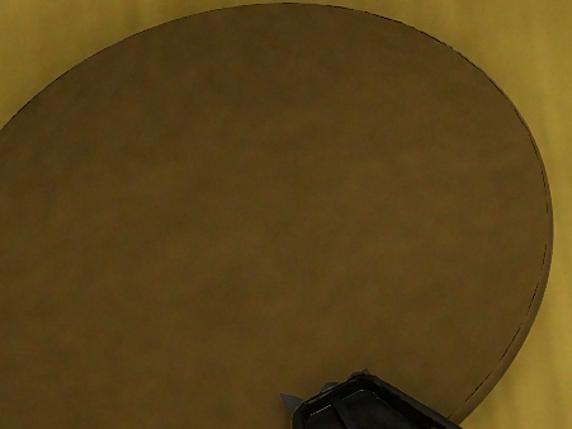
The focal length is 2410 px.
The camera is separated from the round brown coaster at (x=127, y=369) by 36.5 cm.
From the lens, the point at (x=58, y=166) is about 39.2 cm away.
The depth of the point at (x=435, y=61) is 39.0 cm.
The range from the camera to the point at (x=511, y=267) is 36.3 cm.
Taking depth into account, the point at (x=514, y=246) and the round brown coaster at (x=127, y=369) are 6.2 cm apart.
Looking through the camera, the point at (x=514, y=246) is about 36.5 cm away.
